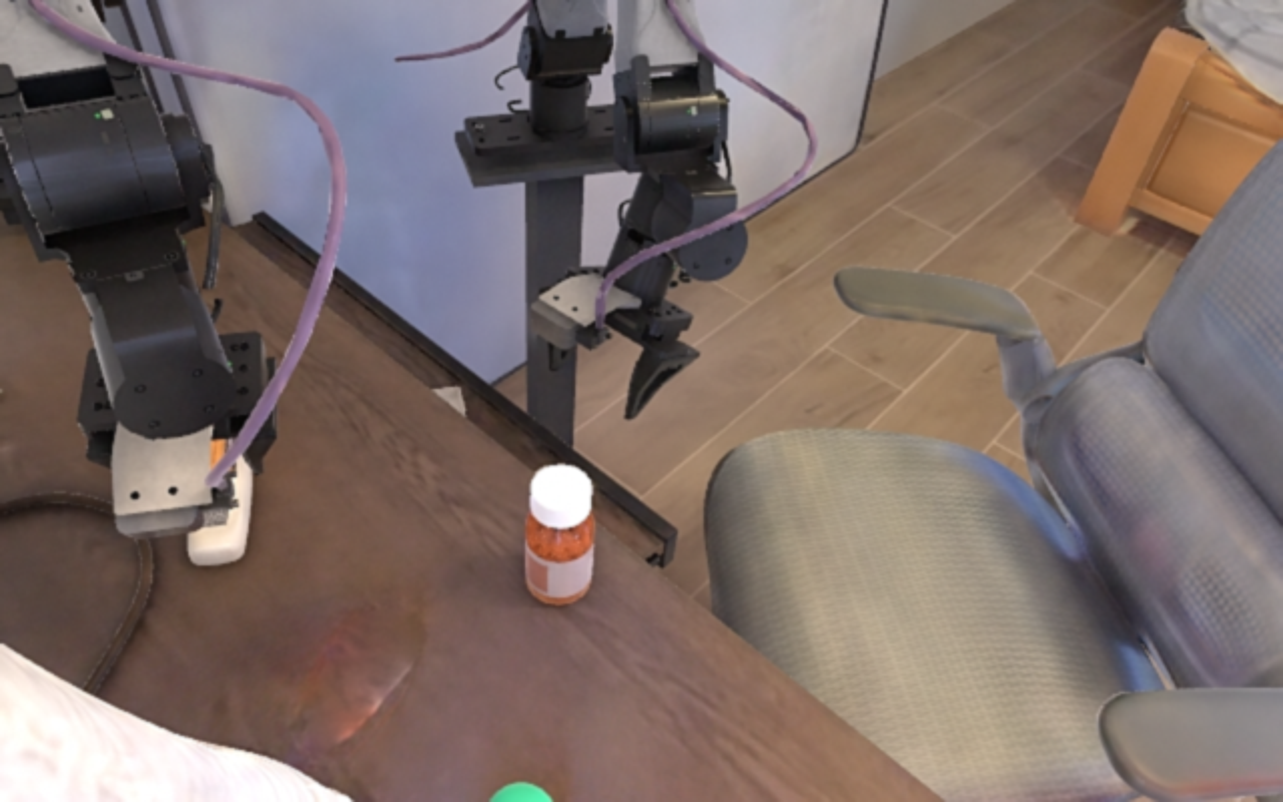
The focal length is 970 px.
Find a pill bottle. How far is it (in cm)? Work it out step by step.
Position in the image: (554, 570)
Opposite edges: (525, 557), (592, 557)
Size in pixels = 592 - 525 = 67 px
Actual size ~ 4.6 cm
Distance from the camera = focal length * actual size / size in pixels = 970 * 4.6 / 67 = 66.6 cm
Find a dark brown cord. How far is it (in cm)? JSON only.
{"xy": [147, 564], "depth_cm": 67.0}
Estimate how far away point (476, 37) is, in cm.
147.3
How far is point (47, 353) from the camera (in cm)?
82.3
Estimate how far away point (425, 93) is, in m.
1.45
